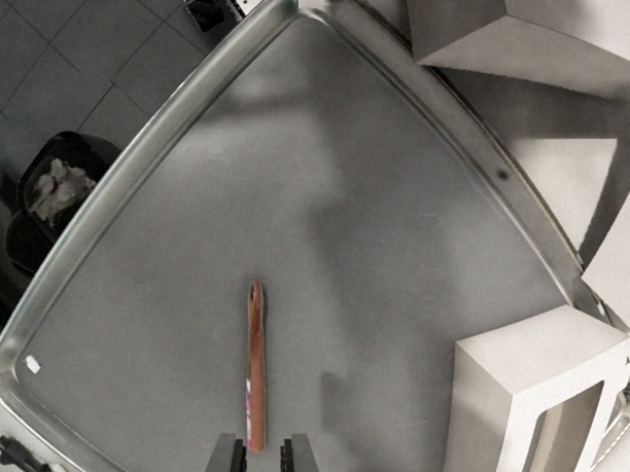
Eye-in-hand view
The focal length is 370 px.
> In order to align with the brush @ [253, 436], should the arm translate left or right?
Left, as far as I can tell.
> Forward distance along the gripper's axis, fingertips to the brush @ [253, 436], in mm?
Approximately 160 mm.
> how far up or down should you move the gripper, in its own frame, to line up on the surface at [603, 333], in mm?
It's 10 mm down in the gripper's frame.
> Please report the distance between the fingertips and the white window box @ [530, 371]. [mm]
195 mm from the fingertips.
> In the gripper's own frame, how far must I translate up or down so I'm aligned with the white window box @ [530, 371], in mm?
Move the gripper 23 mm down.
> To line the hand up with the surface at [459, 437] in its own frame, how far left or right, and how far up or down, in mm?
The gripper should go 155 mm to the right and 100 mm down.
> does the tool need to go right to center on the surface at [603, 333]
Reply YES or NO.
YES
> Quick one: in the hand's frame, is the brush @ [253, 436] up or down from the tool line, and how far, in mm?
You'd move 83 mm down.
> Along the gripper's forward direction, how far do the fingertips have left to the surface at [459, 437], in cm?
Still 15.6 cm.
